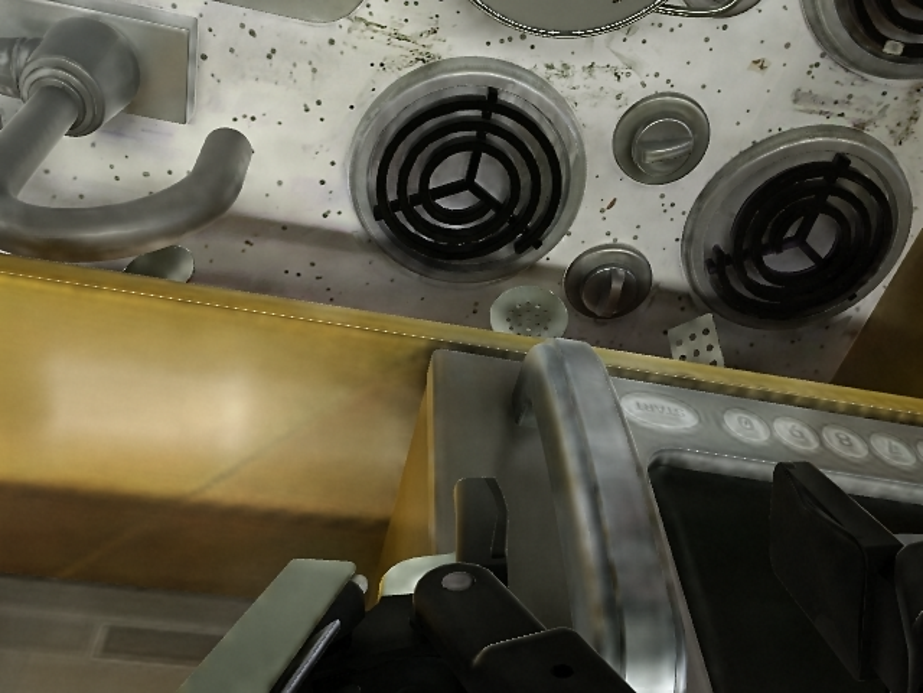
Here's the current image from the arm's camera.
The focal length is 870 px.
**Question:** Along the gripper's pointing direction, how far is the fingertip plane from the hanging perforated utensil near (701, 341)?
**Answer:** Approx. 30.6 cm.

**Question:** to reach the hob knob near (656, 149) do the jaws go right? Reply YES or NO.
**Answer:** YES.

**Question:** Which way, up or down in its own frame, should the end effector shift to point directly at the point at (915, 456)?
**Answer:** Down.

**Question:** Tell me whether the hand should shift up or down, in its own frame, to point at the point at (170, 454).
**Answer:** Down.

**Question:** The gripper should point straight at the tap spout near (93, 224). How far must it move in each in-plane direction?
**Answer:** 15.6 cm to the left and 3.9 cm up.

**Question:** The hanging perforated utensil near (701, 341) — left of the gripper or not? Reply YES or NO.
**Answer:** NO.

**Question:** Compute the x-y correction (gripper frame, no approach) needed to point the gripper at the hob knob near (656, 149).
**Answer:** 7.7 cm to the right and 5.9 cm up.

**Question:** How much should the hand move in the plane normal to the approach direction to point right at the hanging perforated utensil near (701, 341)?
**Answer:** 10.2 cm to the right and 4.3 cm down.

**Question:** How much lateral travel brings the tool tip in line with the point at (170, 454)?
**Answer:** 12.7 cm to the left.

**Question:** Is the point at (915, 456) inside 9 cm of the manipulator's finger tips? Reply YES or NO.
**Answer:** NO.

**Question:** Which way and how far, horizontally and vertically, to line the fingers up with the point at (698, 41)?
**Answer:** 9.6 cm to the right and 11.4 cm up.

